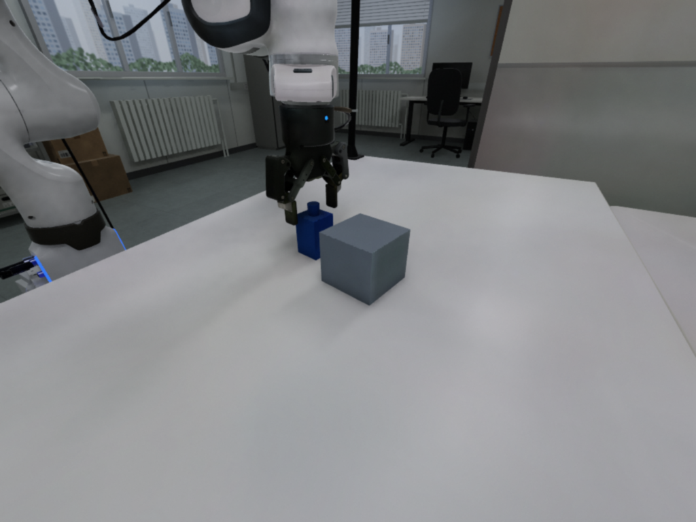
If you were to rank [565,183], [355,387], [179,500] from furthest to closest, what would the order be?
[565,183], [355,387], [179,500]

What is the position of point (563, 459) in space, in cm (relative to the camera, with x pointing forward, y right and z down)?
(24.7, 17.3, 16.0)

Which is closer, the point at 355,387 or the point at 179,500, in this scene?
the point at 179,500

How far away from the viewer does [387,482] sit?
0.233 m

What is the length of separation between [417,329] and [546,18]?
1528 mm

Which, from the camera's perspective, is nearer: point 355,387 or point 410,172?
point 355,387

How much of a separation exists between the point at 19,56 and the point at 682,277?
3.526 ft

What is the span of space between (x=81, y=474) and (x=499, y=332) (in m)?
0.417

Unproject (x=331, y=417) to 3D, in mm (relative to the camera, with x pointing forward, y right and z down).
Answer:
(277, -15, 141)

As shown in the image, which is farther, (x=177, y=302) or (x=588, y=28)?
(x=588, y=28)

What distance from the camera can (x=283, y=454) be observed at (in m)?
0.250

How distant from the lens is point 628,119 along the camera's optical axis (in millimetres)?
1195

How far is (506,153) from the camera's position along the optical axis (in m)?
1.507

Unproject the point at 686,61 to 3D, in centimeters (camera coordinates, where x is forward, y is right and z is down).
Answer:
(105.0, 115.3, -68.0)

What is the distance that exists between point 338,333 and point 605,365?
29.0cm

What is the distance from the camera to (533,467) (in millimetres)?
242

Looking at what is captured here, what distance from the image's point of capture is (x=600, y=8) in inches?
44.37

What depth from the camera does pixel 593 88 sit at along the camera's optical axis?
1.221m

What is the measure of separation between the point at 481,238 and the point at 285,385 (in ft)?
1.493

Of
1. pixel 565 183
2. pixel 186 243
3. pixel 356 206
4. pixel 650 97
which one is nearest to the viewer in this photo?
pixel 186 243

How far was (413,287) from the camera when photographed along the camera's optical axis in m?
0.448

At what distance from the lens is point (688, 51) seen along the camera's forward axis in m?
1.040
